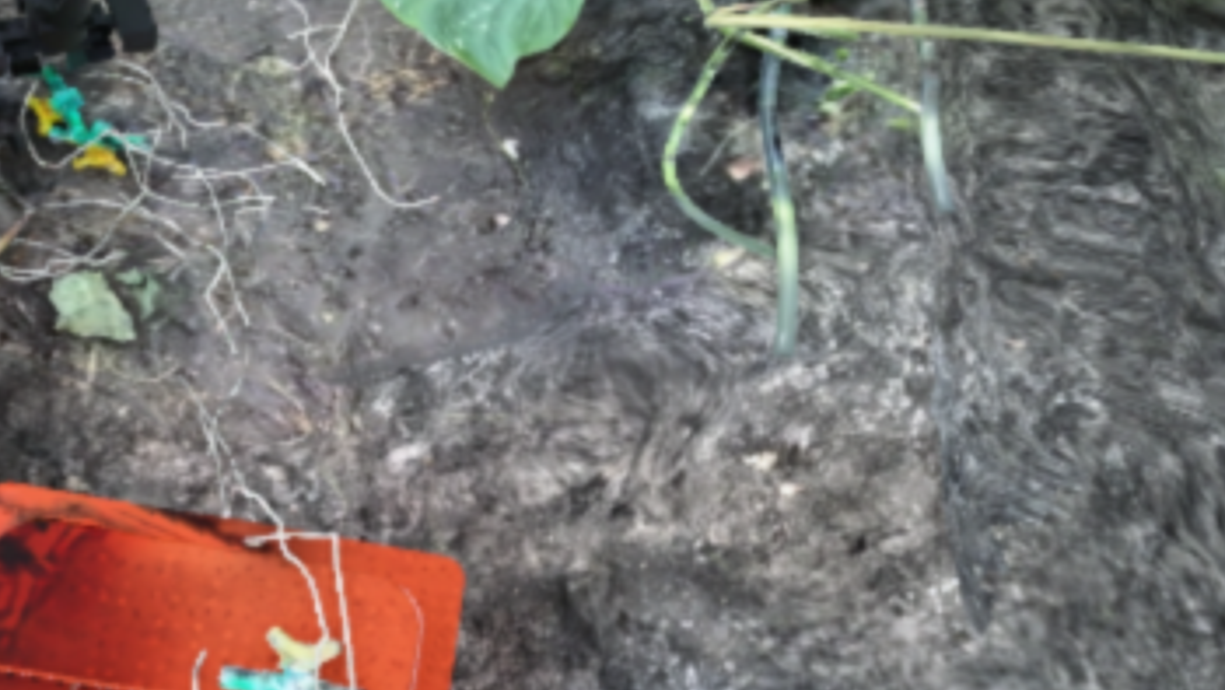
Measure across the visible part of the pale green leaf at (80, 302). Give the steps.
Real size ≈ 6.7 cm
Endpoints: (52, 299), (122, 307)
Size in the image = sqrt((122 - 52)^2 + (307 - 299)^2) = 70 px
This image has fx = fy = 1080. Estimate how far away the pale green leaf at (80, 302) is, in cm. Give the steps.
Depth = focal length * real size / size in the image = 1080 * 6.7 / 70 = 103.4 cm
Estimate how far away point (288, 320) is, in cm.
111.1
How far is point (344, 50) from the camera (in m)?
1.237
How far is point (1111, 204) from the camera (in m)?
1.048
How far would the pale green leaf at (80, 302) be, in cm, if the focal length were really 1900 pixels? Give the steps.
Depth = focal length * real size / size in the image = 1900 * 6.7 / 70 = 181.9 cm
